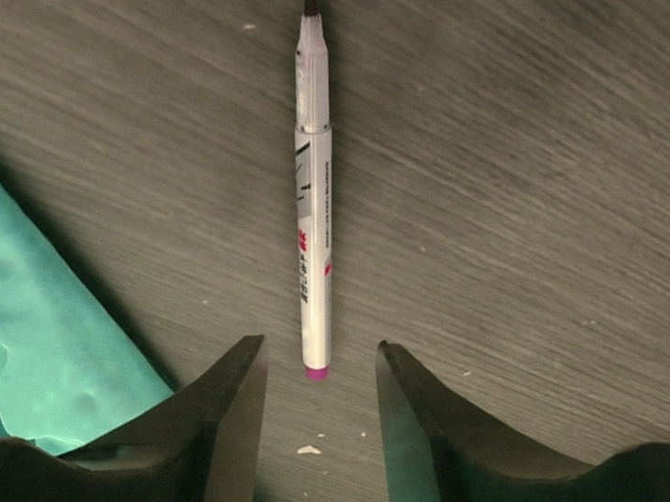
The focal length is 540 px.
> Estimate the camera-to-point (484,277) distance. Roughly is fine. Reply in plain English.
It's roughly 19 cm from the lens.
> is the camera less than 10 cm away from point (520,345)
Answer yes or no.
no
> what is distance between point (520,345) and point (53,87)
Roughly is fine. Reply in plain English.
I get 18 cm.
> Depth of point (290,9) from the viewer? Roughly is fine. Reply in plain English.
Around 13 cm.
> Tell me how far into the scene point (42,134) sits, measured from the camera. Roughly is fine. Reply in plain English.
That's 15 cm.
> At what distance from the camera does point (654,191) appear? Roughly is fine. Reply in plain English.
It's about 17 cm away.
